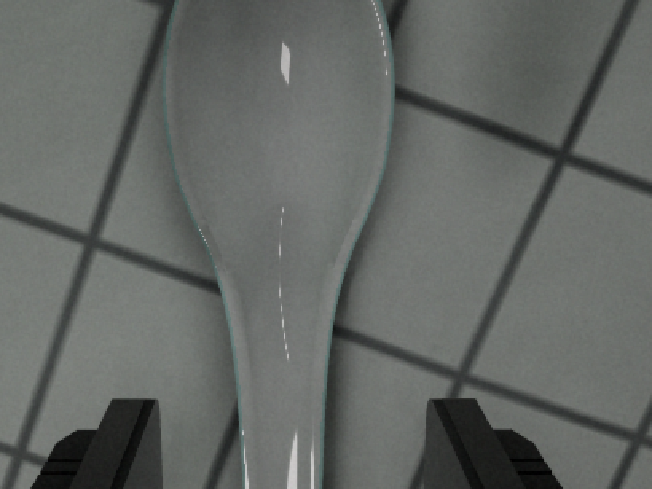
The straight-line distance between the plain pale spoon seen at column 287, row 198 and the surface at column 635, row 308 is 73 mm.
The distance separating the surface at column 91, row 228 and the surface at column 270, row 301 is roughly 38 mm.
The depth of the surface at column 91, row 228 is 197 mm.
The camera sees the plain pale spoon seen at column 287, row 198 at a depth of 195 mm.
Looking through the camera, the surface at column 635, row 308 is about 206 mm away.
